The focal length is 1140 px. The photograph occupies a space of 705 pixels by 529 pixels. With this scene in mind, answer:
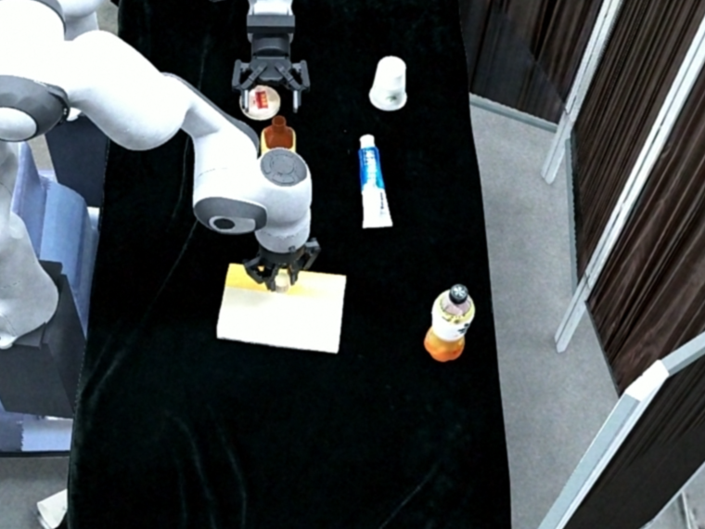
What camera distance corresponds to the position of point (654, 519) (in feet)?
7.87

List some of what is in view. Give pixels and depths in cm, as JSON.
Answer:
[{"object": "orange drink bottle", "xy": [450, 341], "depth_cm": 193.6}]

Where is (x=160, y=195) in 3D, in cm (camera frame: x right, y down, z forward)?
(-36.2, -13.0, 214.7)

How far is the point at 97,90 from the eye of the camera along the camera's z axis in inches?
57.08

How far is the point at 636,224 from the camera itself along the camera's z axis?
2.28 m

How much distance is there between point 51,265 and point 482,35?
126.5 cm

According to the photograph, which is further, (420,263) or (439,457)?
(420,263)

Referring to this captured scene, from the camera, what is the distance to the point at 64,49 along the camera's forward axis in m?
1.45

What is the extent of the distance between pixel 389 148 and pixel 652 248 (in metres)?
0.55

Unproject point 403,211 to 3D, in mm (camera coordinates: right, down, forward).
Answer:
(96, -101, 2163)

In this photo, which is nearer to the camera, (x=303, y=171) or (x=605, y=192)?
(x=303, y=171)

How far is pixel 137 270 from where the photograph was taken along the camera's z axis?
2060mm

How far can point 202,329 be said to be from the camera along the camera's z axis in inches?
79.04

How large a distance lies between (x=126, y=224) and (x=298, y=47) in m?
0.54

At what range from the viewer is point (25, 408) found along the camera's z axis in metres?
2.24

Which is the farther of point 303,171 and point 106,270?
point 106,270

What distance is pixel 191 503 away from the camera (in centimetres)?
184.4

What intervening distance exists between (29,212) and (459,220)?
81.5 cm
